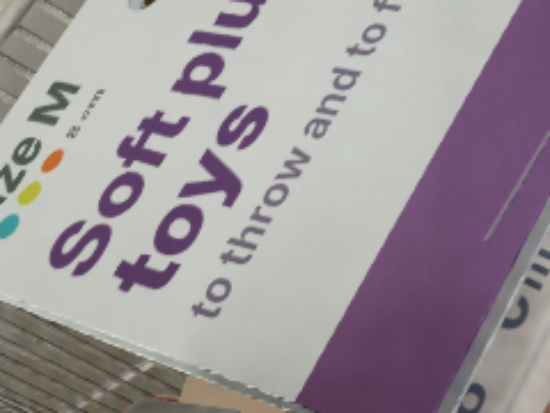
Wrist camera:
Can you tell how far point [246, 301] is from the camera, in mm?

127 mm

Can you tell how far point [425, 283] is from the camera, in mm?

119 mm

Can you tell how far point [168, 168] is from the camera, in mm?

144 mm

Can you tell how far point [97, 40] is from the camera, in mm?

165 mm

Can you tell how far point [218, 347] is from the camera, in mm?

126 mm

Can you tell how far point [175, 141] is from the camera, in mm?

146 mm

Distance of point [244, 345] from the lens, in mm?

124 mm

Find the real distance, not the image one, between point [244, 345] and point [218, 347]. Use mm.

3 mm

